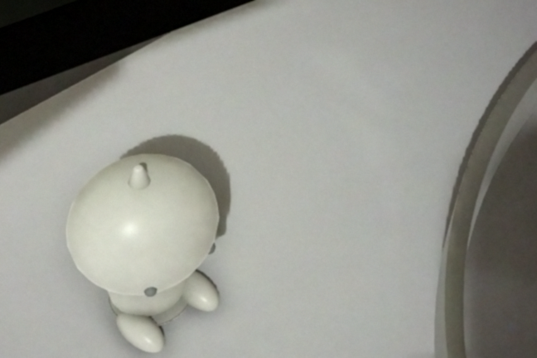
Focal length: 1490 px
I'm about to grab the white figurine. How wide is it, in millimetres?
About 46 millimeters.
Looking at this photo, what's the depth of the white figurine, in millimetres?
About 455 millimeters.
